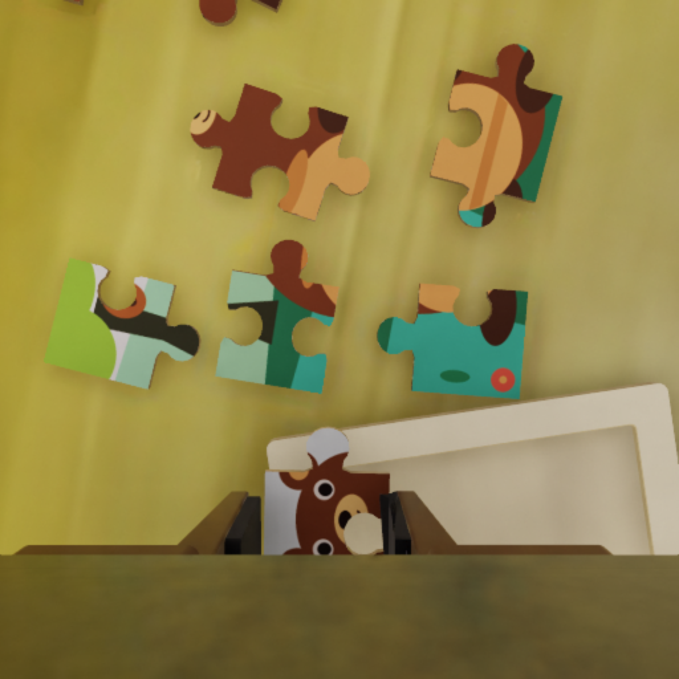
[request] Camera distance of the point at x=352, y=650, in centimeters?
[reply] That's 7.0 cm.
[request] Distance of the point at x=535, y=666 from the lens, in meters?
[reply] 0.066 m from the camera.
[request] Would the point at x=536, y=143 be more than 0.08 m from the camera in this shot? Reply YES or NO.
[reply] YES
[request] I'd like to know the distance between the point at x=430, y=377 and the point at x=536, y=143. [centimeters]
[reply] Roughly 6.9 cm in a straight line.
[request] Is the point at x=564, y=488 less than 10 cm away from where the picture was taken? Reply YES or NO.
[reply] NO
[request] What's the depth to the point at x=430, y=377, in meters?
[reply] Around 0.202 m.
